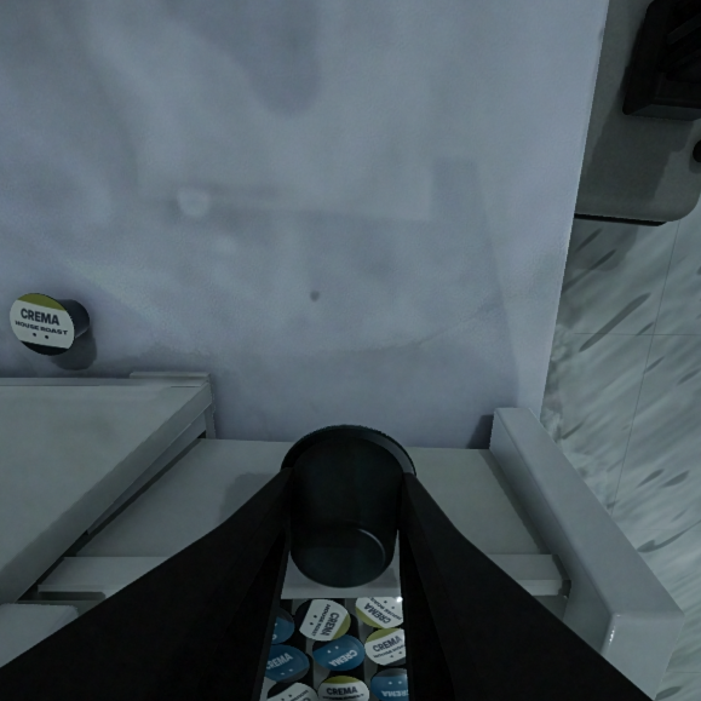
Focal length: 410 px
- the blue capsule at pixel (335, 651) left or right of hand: left
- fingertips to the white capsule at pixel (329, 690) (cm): left by 2.7, down by 27.1 and forward by 8.0
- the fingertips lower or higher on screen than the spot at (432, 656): higher
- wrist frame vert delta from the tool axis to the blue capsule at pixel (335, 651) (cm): down by 23.6
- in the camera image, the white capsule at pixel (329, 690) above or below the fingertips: below
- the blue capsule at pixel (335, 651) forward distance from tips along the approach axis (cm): 8.7
